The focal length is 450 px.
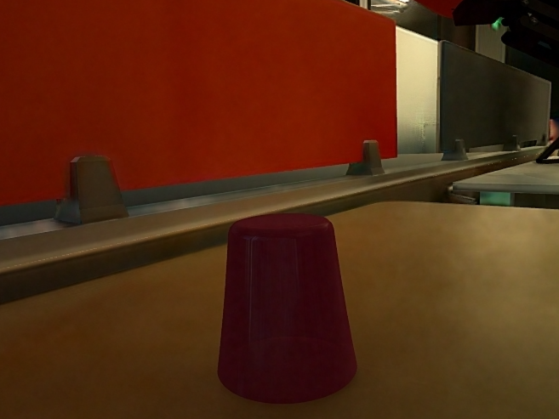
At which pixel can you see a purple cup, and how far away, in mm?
(263, 351), 211 mm

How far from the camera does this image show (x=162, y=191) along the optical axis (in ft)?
3.564

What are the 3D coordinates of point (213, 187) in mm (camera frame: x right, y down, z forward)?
(-169, -56, 1140)

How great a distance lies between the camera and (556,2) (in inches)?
8.48

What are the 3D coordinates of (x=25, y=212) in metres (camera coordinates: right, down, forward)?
(-0.457, 0.005, 0.812)

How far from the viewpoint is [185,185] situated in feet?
4.028

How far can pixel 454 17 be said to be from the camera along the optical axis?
22.1 centimetres

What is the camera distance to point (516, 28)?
21.5cm

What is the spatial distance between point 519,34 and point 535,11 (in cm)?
1.1

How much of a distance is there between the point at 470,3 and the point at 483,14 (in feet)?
0.042

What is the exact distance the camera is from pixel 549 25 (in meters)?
0.213

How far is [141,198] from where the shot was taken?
954 millimetres

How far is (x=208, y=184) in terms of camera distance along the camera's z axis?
1.252 meters
